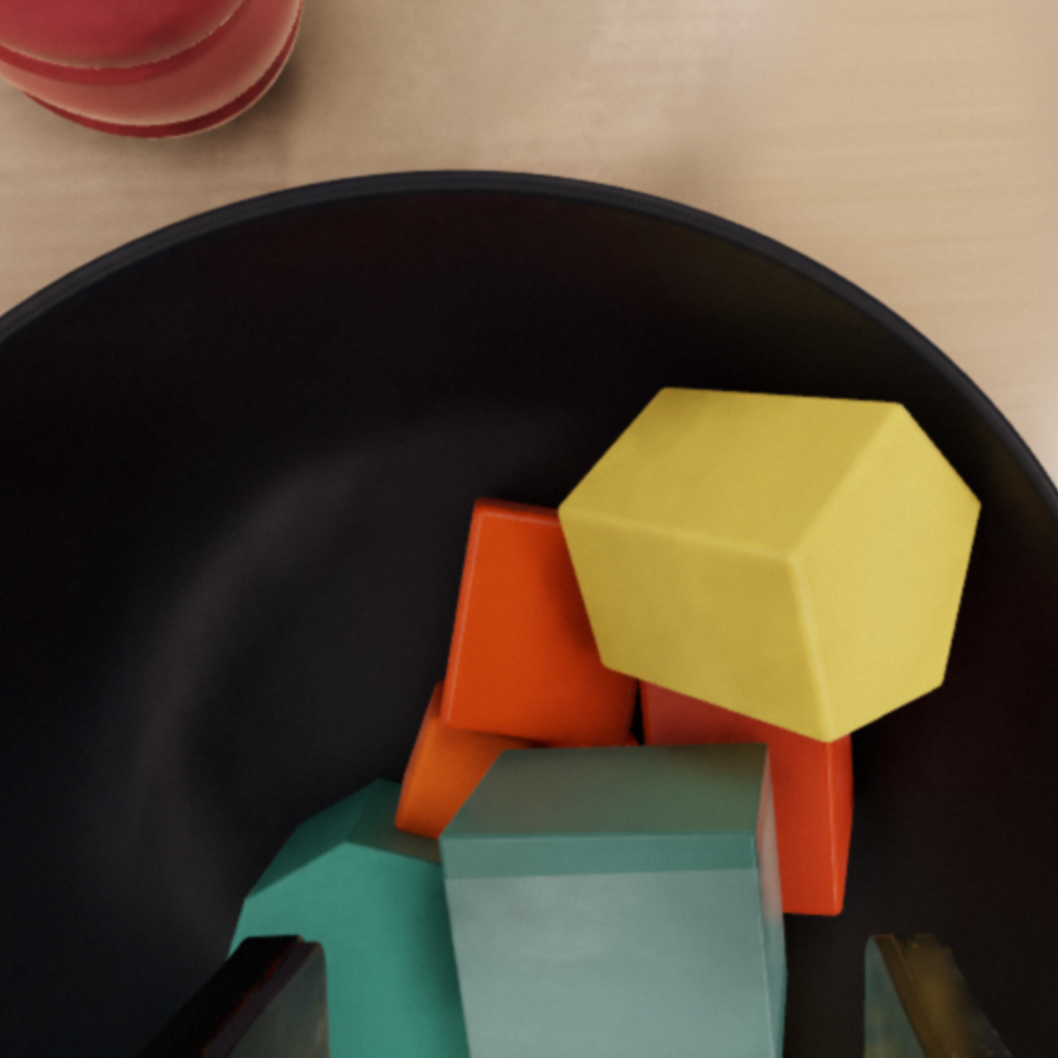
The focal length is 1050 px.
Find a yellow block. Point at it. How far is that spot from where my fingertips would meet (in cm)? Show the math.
Where the fingertips would meet: pixel (603, 984), depth ≈ 11.7 cm
Yellow block: pixel (781, 607), depth ≈ 11.5 cm
Ahead = object depth - fingertip depth = 11.5 - 11.7 = -0.2 cm
Right of the fingertips ≈ 2.0 cm
Down from the fingertips ≈ -4.2 cm
Total distance = sqrt(ahead^2 + right^2 + down^2) = sqrt((-0.2)^2 + 2.0^2 + (-4.2)^2) = 4.7 cm
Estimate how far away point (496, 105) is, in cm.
17.7
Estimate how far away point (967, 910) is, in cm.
16.6
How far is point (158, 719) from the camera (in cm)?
17.3
